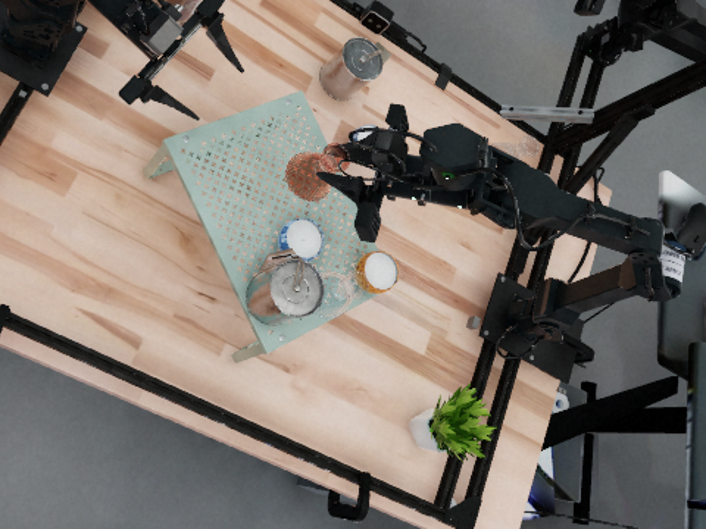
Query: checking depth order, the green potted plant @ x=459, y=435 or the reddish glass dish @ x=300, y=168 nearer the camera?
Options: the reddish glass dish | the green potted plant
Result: the reddish glass dish
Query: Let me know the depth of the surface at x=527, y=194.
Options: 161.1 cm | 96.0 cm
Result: 96.0 cm
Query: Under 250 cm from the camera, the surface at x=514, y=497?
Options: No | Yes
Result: Yes
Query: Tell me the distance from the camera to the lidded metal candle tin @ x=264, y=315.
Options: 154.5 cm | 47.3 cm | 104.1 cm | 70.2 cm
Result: 104.1 cm
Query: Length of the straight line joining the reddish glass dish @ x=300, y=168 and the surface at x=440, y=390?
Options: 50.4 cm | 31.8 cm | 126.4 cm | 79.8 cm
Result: 50.4 cm
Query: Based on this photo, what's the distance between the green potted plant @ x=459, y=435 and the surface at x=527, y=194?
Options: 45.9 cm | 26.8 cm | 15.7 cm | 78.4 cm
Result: 45.9 cm
